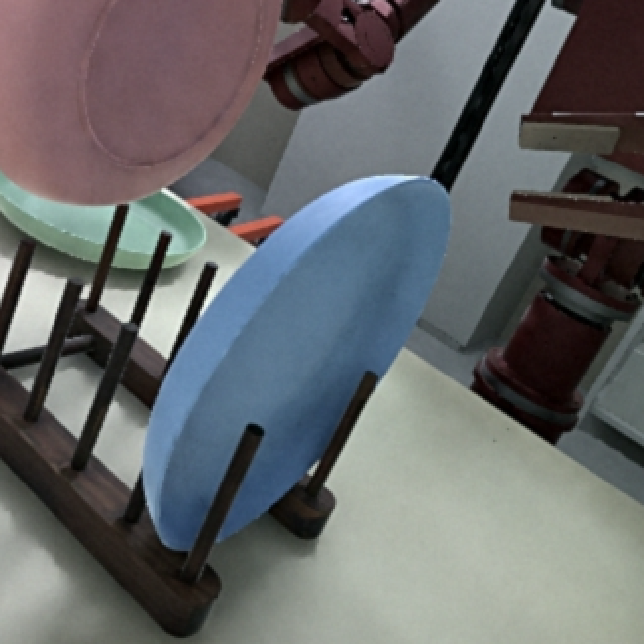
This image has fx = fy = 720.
How far is the spot at pixel 189,464 from me, looking through this camera?
32.5 centimeters
How far is the pink plate @ 106,24 from me, looking through this camera?
29.1 centimeters
How far is the spot at pixel 633,641 from me, looking through this camera?
44.3 centimeters
How far is the spot at pixel 347,615 from me, looking through this camera?
36.1 centimeters
How far is the spot at pixel 327,26 from me, looking through this camera?
69.3 centimeters
How far is the spot at pixel 113,270 from me, looking through this camera?
57.6 centimeters
